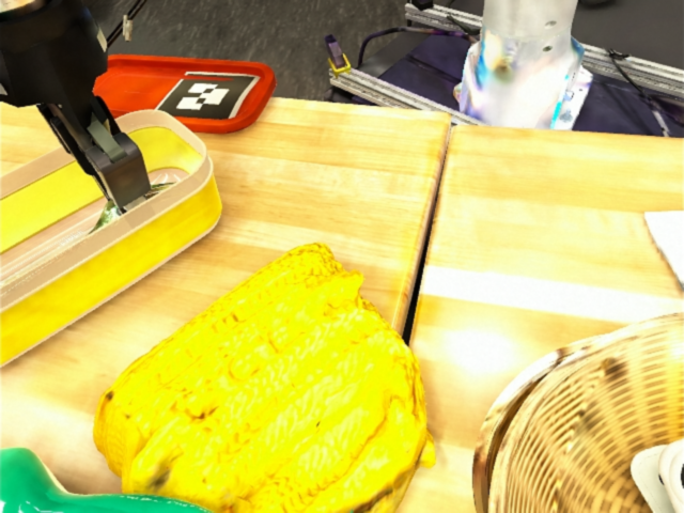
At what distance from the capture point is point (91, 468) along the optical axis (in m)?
0.315

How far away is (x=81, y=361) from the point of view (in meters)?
0.363

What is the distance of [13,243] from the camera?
41.8 cm

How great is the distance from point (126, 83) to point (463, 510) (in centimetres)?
55.7

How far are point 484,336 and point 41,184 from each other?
1.181 ft

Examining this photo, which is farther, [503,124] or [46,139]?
[503,124]

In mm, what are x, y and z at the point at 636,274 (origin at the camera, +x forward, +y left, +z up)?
(365, -210, -13)

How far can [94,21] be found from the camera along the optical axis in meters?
0.323

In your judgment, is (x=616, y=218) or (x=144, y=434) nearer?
(x=144, y=434)

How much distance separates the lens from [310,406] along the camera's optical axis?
0.965 feet

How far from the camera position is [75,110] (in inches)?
12.09

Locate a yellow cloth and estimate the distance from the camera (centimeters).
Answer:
(261,387), 29.2 centimeters

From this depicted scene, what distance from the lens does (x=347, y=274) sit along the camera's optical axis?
321 mm

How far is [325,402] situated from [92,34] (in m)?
0.259

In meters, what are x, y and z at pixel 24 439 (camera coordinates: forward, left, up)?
(0.330, 0.205, -0.118)

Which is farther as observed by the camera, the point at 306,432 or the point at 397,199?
the point at 397,199

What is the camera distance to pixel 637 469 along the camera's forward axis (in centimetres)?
25.3

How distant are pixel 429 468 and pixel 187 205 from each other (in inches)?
9.73
